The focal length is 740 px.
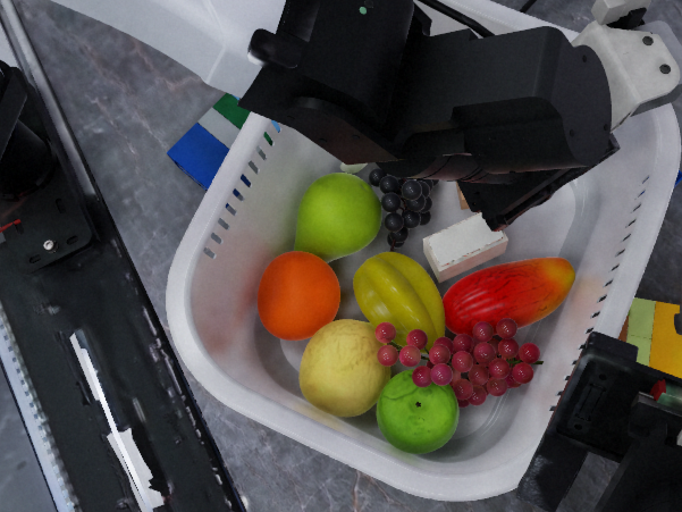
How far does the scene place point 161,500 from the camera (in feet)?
2.036

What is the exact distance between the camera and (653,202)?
482mm

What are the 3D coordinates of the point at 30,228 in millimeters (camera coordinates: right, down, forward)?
(-270, -24, 675)

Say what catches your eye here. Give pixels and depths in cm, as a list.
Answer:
- green pear [323, 233]: 59.7 cm
- mango [501, 290]: 57.6 cm
- orange [292, 283]: 57.5 cm
- red grapes [436, 370]: 54.0 cm
- green fruit [428, 417]: 55.1 cm

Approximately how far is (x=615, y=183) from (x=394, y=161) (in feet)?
0.887

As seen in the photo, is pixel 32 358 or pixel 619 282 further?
pixel 32 358

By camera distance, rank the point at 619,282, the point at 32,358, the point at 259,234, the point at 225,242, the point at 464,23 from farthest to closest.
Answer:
the point at 32,358 → the point at 259,234 → the point at 225,242 → the point at 619,282 → the point at 464,23

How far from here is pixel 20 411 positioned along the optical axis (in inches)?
26.55

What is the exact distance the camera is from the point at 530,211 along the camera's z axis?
2.112 ft

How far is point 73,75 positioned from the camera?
29.31 inches

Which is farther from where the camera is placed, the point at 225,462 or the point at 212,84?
the point at 225,462

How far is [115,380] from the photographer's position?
0.654 meters

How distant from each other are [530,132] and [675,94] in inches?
5.30

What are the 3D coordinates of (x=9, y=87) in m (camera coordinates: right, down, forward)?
(-0.243, -0.124, 0.570)

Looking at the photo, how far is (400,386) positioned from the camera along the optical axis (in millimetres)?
562

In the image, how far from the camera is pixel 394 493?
59.6 cm

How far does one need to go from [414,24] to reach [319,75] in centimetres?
8.4

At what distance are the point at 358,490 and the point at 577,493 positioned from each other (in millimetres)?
176
